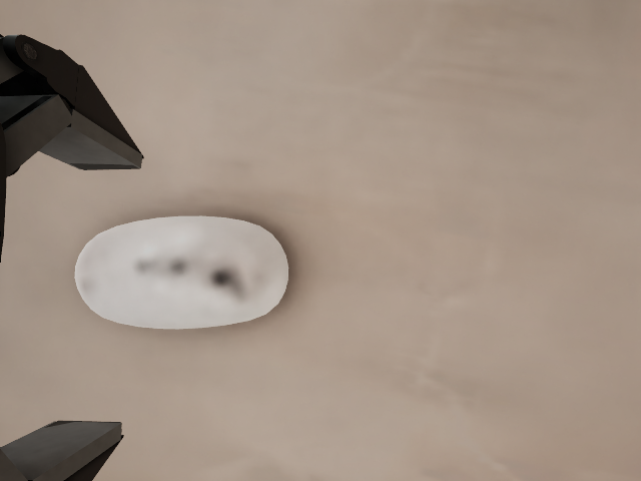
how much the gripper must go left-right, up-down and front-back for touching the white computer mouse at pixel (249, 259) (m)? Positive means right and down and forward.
0.05, -0.01, 0.01
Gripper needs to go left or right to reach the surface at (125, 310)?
left
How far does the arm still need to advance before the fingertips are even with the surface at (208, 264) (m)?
0.01
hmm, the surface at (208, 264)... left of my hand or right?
right
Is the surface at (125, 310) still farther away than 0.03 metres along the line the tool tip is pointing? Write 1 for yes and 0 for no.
0
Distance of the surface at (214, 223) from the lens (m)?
0.17
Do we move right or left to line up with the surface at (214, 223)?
right
